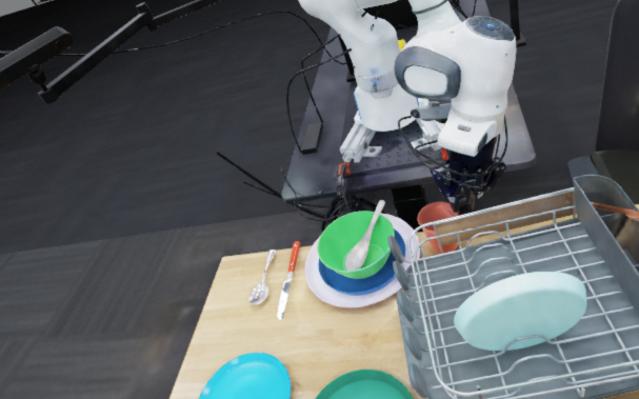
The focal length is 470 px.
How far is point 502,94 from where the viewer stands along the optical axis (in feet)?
2.280

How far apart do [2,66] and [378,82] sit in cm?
70.8

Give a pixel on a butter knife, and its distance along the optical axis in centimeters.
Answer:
[293,255], 106.1 centimeters

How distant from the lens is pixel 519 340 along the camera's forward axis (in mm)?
686

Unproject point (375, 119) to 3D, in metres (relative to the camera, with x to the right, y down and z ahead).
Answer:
(0.133, -0.190, 1.114)

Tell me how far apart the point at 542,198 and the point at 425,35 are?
1.163 feet

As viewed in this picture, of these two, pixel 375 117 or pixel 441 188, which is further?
pixel 375 117

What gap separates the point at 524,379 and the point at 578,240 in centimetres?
27.6

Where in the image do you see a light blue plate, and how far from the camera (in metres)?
(504, 306), 0.610 metres

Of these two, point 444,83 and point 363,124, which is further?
point 363,124

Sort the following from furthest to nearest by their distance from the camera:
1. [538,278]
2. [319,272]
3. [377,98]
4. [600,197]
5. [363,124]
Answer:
[363,124] > [377,98] > [319,272] > [600,197] > [538,278]

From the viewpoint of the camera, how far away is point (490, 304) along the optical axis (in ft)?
1.990

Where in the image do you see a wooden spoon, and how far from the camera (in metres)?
(634, 214), 0.646 metres

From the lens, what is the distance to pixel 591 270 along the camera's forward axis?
0.766 metres

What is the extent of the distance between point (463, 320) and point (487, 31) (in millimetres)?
403

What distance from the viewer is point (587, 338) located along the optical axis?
694 mm

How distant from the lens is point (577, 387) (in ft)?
1.999

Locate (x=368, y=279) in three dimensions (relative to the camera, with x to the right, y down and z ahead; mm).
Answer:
(100, 159, 949)

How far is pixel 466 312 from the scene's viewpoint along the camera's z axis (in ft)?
2.079

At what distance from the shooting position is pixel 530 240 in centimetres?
85.2
